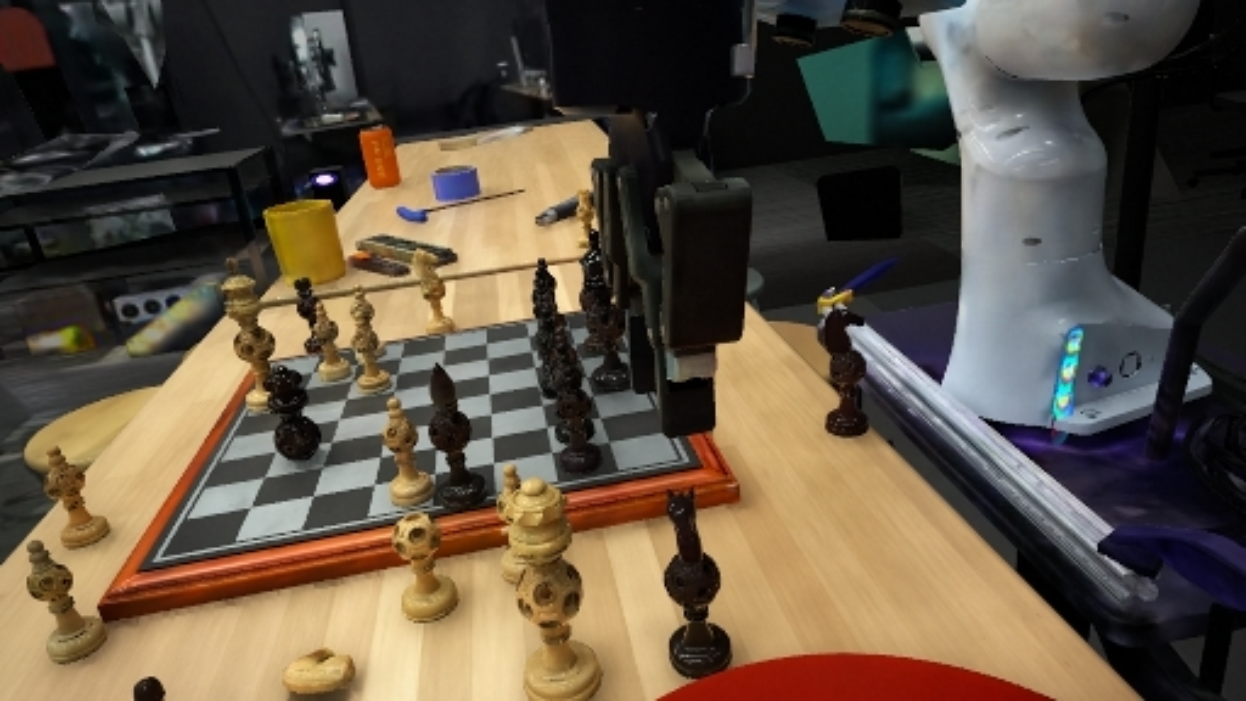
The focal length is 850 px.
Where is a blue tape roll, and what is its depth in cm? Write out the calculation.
Pixel: (458, 181)
Endpoints: (433, 187), (478, 178)
Apparent size = √((478 - 433)² + (187 - 178)²) = 46 px
True size ≈ 8.6 cm
Depth = focal length · true size / apparent size = 850 · 8.6 / 46 = 158.9 cm
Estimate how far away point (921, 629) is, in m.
0.41
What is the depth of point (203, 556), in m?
0.50
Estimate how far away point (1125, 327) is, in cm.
71.1
